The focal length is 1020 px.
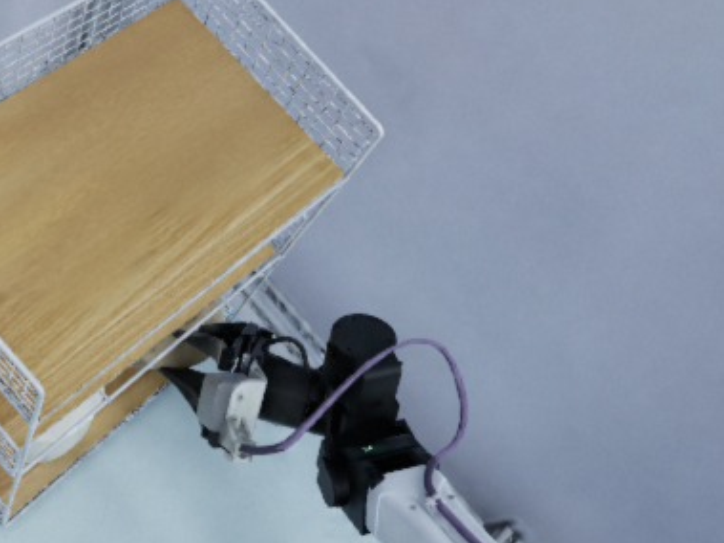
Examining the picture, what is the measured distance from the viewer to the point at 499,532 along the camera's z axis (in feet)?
3.89

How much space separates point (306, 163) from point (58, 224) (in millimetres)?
191

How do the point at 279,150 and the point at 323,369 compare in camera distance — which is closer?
the point at 279,150

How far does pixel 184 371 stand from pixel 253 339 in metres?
0.07

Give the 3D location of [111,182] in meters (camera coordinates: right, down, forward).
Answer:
(-0.174, -0.062, 0.702)

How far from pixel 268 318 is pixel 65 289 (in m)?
0.53

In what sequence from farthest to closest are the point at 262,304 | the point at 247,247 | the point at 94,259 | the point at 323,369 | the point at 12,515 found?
the point at 262,304 → the point at 12,515 → the point at 323,369 → the point at 247,247 → the point at 94,259

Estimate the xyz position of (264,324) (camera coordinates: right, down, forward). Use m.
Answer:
(-0.113, 0.060, 1.175)

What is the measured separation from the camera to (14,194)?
0.67 meters

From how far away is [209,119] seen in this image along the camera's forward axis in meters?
0.75

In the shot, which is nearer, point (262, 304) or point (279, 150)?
point (279, 150)

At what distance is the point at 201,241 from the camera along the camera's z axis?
710 mm

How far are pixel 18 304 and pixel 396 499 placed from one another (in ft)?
1.08

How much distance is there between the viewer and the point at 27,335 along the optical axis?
64.2cm

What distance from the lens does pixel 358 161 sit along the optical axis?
0.76 meters

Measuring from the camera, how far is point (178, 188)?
71.9 cm

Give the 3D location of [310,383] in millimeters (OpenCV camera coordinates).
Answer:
(-46, 98, 898)

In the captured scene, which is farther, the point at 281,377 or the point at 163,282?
the point at 281,377

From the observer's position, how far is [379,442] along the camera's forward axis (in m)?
0.87

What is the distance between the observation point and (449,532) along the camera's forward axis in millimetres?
762

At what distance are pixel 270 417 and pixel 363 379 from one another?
11.6 cm

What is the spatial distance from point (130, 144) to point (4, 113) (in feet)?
0.29

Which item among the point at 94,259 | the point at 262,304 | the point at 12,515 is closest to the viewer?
the point at 94,259
